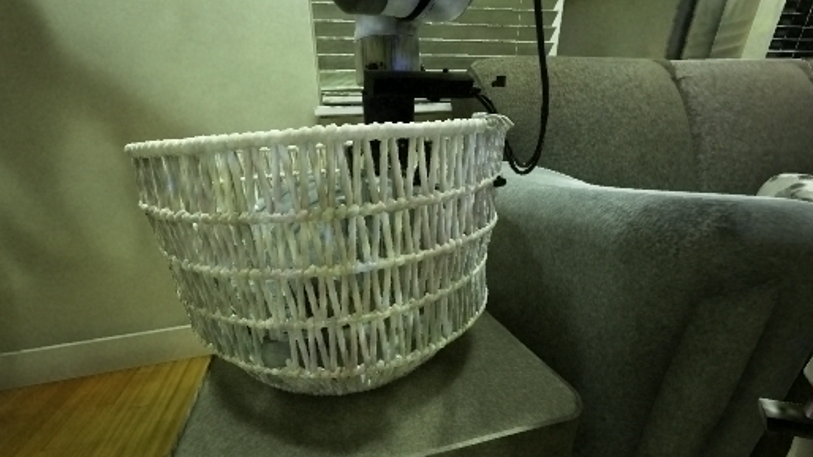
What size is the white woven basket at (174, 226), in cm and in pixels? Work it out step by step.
Real span ≈ 37.4 cm
Edges: (172, 274), (488, 245)
Span in pixels = √((488 - 172)² + (274 - 245)²) = 317 px
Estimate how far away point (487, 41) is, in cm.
107.7
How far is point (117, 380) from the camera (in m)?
1.133
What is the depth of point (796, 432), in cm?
12.6
